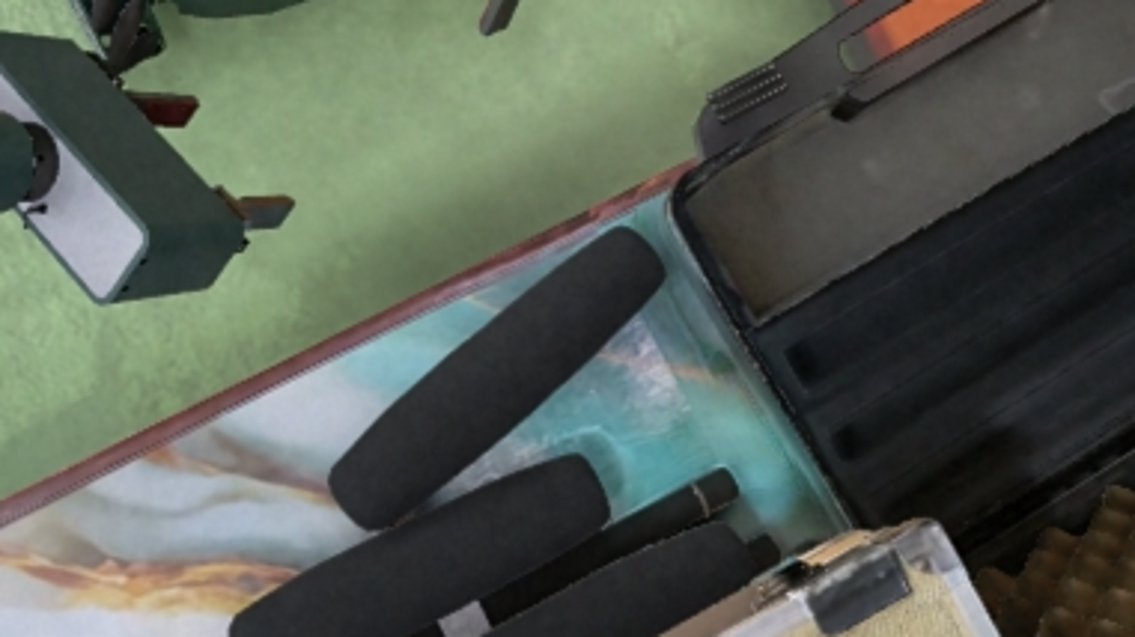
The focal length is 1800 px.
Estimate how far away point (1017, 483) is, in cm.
102.6
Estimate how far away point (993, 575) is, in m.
0.980
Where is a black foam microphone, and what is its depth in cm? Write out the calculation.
Location: (516, 373)
Opposite edges: (340, 508), (654, 247)
Size in pixels = sqrt((654 - 340)**2 + (508 - 247)**2) = 408 px
Real size ~ 22.8 cm
Depth = focal length * real size / size in pixels = 1800 * 22.8 / 408 = 100.6 cm
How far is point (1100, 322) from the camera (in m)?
1.054
